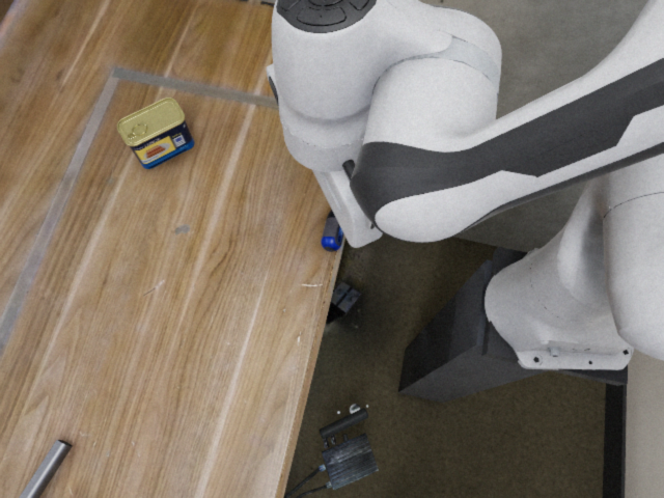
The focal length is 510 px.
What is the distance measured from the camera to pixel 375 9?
0.332 metres

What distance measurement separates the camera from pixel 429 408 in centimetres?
157.2

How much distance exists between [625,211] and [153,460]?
656 millimetres

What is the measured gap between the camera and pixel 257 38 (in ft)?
3.173

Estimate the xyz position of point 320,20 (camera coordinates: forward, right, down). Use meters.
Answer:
(0.330, -0.008, -0.148)

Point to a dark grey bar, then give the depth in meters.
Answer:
[48,466], 0.688 meters

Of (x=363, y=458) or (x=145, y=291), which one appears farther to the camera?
(x=363, y=458)

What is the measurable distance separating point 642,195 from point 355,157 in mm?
250

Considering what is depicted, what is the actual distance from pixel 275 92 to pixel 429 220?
0.229m

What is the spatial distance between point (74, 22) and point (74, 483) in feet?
2.678

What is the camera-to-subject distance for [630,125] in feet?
0.855

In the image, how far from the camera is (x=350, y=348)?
1.634m

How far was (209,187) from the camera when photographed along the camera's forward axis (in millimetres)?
856

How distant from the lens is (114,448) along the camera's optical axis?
71.2 cm

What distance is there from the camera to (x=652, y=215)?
42.2 cm

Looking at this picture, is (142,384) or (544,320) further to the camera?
(142,384)

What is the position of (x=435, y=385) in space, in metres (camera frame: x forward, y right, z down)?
(1.265, 0.256, 0.339)

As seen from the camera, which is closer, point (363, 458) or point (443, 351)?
point (443, 351)
